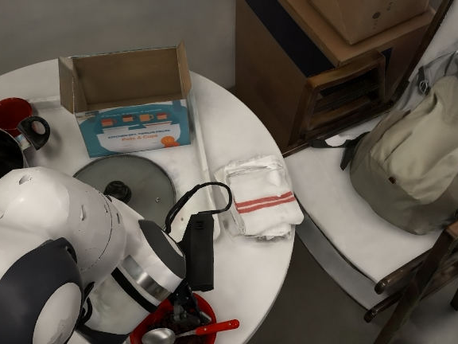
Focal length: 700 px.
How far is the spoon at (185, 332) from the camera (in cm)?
137.8
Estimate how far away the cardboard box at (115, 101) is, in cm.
145.6
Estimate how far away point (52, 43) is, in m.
1.97
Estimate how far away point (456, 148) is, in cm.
165.5
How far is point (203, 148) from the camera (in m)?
1.59
